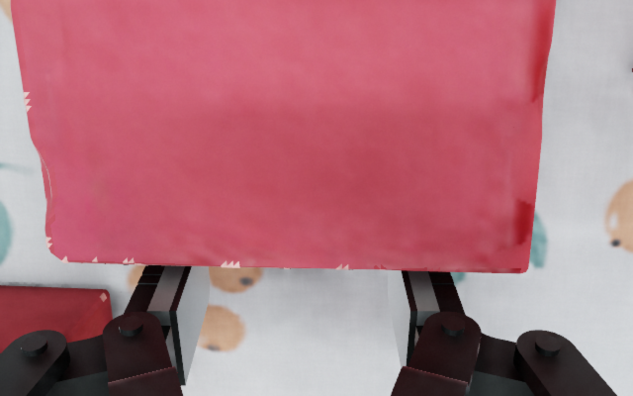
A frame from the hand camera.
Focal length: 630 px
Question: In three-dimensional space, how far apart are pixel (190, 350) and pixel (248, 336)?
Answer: ~5.6 cm

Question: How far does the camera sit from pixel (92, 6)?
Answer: ~13.2 cm

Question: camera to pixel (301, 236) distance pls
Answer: ~14.5 cm

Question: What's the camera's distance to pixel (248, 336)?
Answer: ~21.1 cm

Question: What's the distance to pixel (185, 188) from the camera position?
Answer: ~14.3 cm

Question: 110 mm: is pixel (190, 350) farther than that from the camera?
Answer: yes

